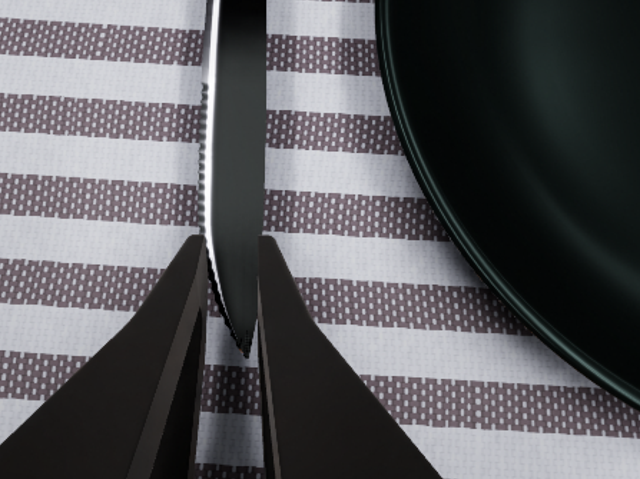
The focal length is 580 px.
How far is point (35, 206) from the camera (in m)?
0.150
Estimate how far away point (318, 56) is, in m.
0.160
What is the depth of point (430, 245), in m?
0.148
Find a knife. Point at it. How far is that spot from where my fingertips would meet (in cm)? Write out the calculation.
Where the fingertips would meet: at (232, 255), depth ~ 12.4 cm
Knife: at (229, 225), depth ~ 12.7 cm
Forward = object depth - fingertip depth = 12.7 - 12.4 = 0.3 cm
Right of the fingertips ~ -0.1 cm
Down from the fingertips ~ -0.6 cm
Total distance = sqrt(forward**2 + right**2 + down**2) = sqrt(0.3**2 + (-0.1)**2 + (-0.6)**2) = 0.7 cm
